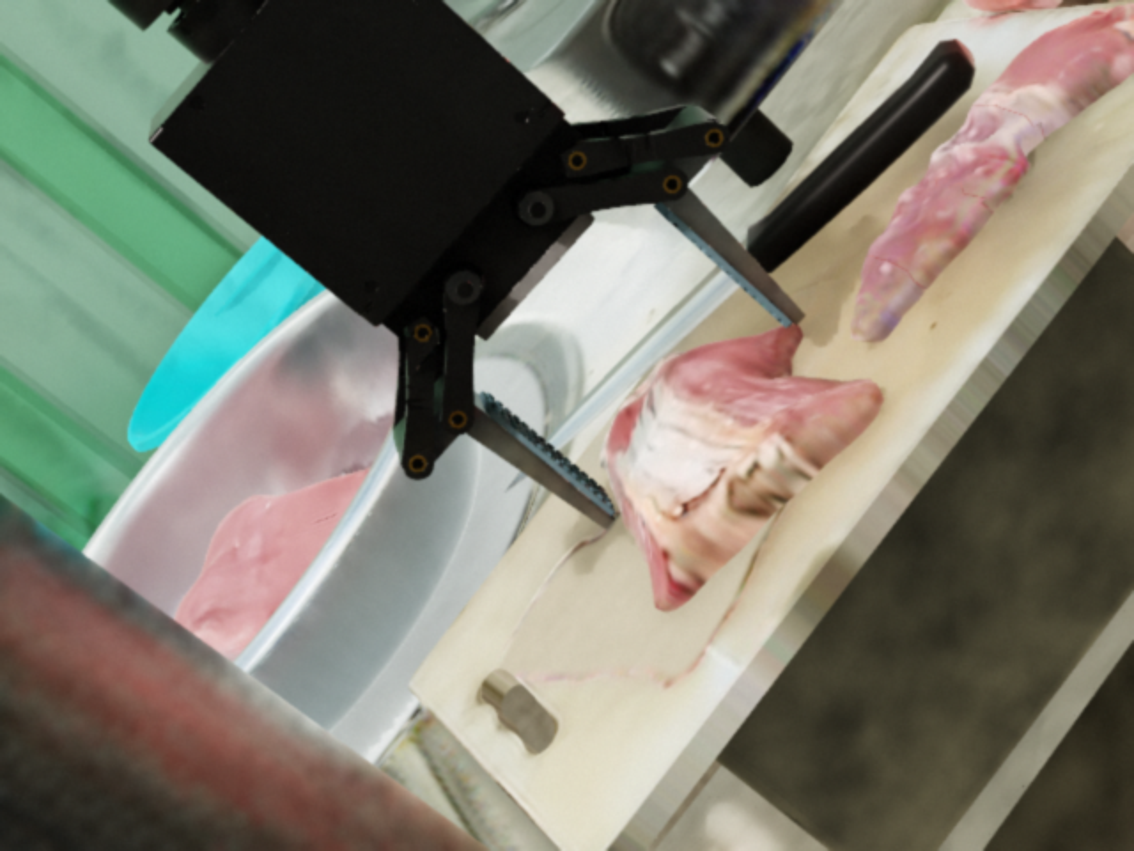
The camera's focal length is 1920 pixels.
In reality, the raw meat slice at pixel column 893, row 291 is 0.02 m wide.
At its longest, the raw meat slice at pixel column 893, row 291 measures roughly 0.03 m.
